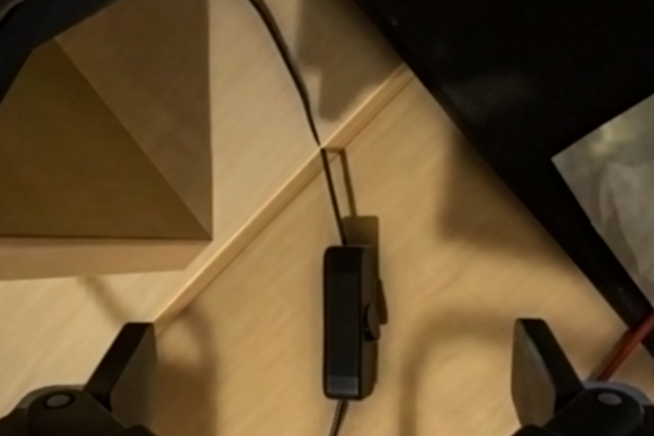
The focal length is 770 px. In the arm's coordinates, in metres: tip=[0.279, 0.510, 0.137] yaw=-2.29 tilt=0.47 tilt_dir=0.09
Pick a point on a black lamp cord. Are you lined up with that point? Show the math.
Black lamp cord: pixel (340, 415)
Where the gripper would land: (430, 305)
Error right in the picture ≈ -0.034 m
Error up in the picture ≈ -0.043 m
Picture right, in the arm's axes = (cos(yaw), sin(yaw)) = (cos(-2.29), sin(-2.29)) = (-0.659, -0.752)
Picture up, in the arm's axes = (-sin(yaw), cos(yaw)) = (0.752, -0.659)
Move = error right × picture right + error up × picture up = -0.034 × (-0.659, -0.752) + (-0.043) × (0.752, -0.659) = (-0.010, 0.054) m
Goal = tip + move = (0.279, 0.510) + (-0.010, 0.054) = (0.269, 0.564) m
Length of the move = √((-0.010)² + 0.054²) = 0.055 m
Lined up (within 0.02 m)? 0.055 ≥ 0.02, so no
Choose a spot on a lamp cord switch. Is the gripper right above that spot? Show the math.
Lamp cord switch: pixel (354, 353)
Where the gripper would land: (430, 305)
Error right in the picture ≈ -0.024 m
Error up in the picture ≈ -0.017 m
Picture right, in the arm's axes = (cos(yaw), sin(yaw)) = (cos(-2.29), sin(-2.29)) = (-0.659, -0.752)
Picture up, in the arm's axes = (-sin(yaw), cos(yaw)) = (0.752, -0.659)
Move = error right × picture right + error up × picture up = -0.024 × (-0.659, -0.752) + (-0.017) × (0.752, -0.659) = (0.003, 0.029) m
Goal = tip + move = (0.279, 0.510) + (0.003, 0.029) = (0.282, 0.539) m
Length of the move = √(0.003² + 0.029²) = 0.029 m
Lined up (within 0.02 m)? 0.029 ≥ 0.02, so no
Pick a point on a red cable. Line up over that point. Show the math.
Red cable: pixel (644, 324)
Where the gripper would land: (430, 305)
Error right in the picture ≈ 0.076 m
Error up in the picture ≈ -0.004 m
Picture right, in the arm's axes = (cos(yaw), sin(yaw)) = (cos(-2.29), sin(-2.29)) = (-0.659, -0.752)
Picture up, in the arm's axes = (-sin(yaw), cos(yaw)) = (0.752, -0.659)
Move = error right × picture right + error up × picture up = 0.076 × (-0.659, -0.752) + (-0.004) × (0.752, -0.659) = (-0.053, -0.055) m
Goal = tip + move = (0.279, 0.510) + (-0.053, -0.055) = (0.226, 0.455) m
Length of the move = √((-0.053)² + (-0.055)²) = 0.076 m
Lined up before moving (within 0.02 m)? 0.076 ≥ 0.02, so no
